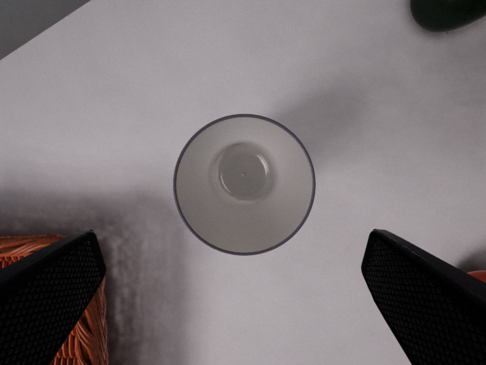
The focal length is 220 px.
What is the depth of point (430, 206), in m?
0.20
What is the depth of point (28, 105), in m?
0.20
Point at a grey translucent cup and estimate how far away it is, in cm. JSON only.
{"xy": [240, 162], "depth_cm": 19.7}
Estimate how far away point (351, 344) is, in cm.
21.9
